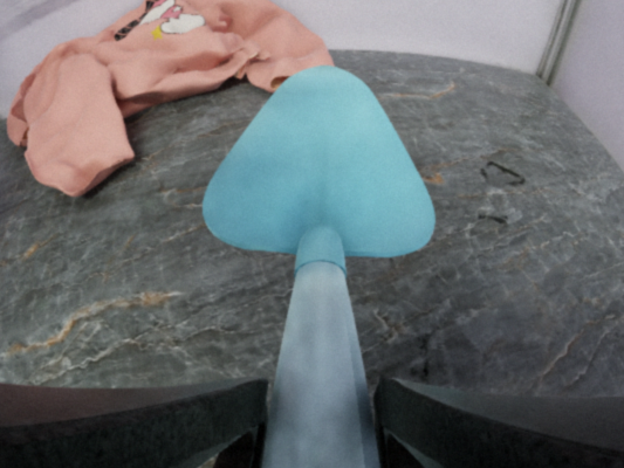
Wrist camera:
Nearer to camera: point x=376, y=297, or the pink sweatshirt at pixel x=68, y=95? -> point x=376, y=297
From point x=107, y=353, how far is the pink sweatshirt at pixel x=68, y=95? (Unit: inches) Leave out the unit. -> 12.7
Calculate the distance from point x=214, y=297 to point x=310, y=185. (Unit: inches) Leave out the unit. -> 4.9
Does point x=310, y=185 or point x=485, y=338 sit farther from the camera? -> point x=485, y=338
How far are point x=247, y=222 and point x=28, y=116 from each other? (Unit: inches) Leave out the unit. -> 18.6
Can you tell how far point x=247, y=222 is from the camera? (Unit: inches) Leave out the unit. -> 3.7
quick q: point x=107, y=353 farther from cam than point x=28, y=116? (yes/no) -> No
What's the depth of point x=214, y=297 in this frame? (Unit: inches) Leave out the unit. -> 7.9
